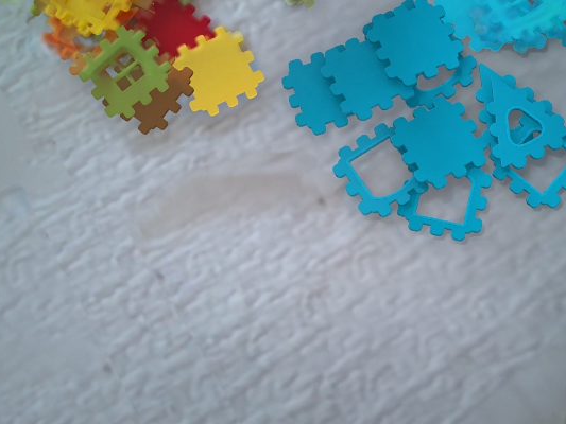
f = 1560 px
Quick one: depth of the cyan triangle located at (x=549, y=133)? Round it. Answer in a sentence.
Judging by eye, the cyan triangle located at (x=549, y=133) is 101 cm from the camera.
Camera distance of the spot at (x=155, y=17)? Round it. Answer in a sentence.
The camera sees the spot at (x=155, y=17) at a depth of 106 cm.
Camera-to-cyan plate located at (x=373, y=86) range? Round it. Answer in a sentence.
The image puts the cyan plate located at (x=373, y=86) at a depth of 103 cm.
